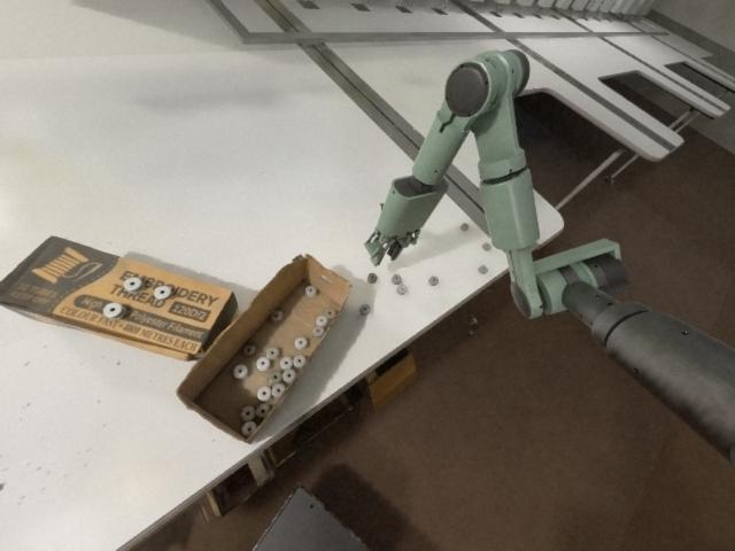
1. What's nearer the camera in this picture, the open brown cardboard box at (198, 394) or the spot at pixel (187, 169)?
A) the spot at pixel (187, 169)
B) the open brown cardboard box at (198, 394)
B)
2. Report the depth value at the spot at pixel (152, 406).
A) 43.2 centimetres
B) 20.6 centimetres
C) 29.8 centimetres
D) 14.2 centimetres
A)
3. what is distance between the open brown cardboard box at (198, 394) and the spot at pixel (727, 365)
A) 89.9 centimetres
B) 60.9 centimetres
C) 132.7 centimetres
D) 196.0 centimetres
B)
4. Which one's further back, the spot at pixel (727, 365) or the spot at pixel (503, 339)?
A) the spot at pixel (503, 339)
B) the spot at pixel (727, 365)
A)
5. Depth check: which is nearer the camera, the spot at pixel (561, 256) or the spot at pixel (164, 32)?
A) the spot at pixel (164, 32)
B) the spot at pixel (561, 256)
B)
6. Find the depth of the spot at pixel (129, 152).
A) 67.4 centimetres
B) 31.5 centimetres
A)
